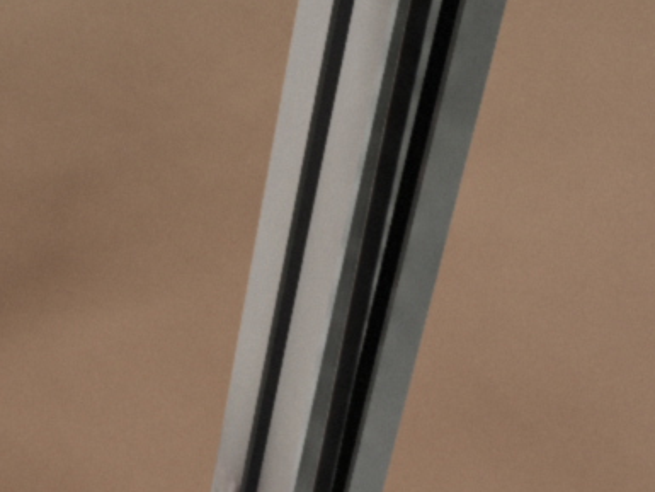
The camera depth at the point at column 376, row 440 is 0.77 meters.
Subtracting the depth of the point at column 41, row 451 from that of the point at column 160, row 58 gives 0.26 meters.
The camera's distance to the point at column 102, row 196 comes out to 1.58 meters.
